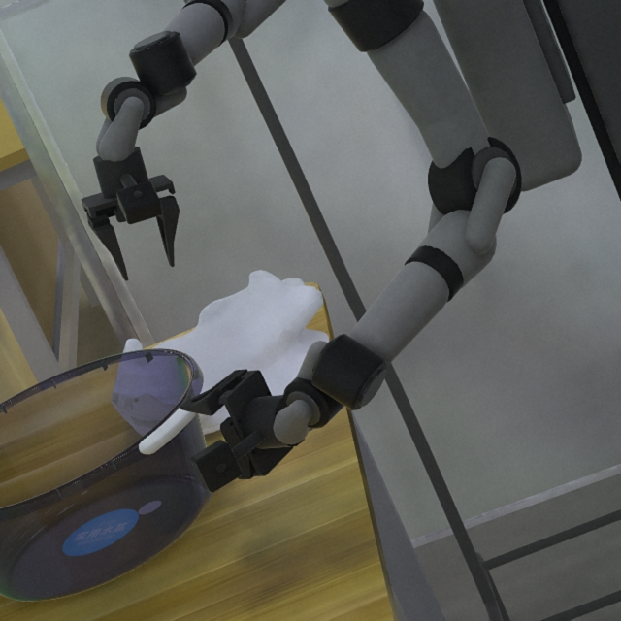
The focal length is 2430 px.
Quick check: how far is the surface at (593, 62) from the black clothes rack @ (448, 506)?
Answer: ~3.2 feet
Does the black clothes rack @ (448, 506) appear closer to the camera than the surface at (515, 16) in this picture? Return a boolean.
Answer: False
need distance the surface at (215, 343) to the surface at (515, 16)
Answer: ~2.1 feet
I'd like the distance from the camera to the surface at (593, 62).
Answer: ~9.1 feet
How far is the surface at (215, 343) from where the picture was taken?
Answer: ~10.3 feet
Depth reading at the surface at (533, 16)?
Answer: ~9.1 feet
